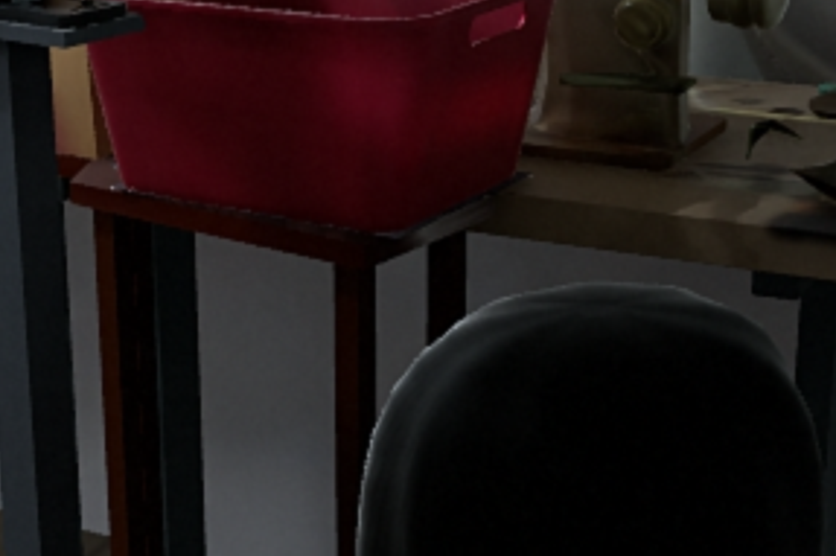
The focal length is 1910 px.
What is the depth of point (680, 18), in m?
1.68
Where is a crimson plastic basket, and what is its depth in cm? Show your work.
Location: (365, 109)
Endpoints: (93, 75), (529, 104)
Size in the image = √((529 - 93)² + (104 - 75)²) = 437 px
Actual size ≈ 36.8 cm
Depth = focal length · actual size / size in the image = 1910 · 36.8 / 437 = 160.8 cm
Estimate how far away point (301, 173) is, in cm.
152.9
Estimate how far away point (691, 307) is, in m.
1.39
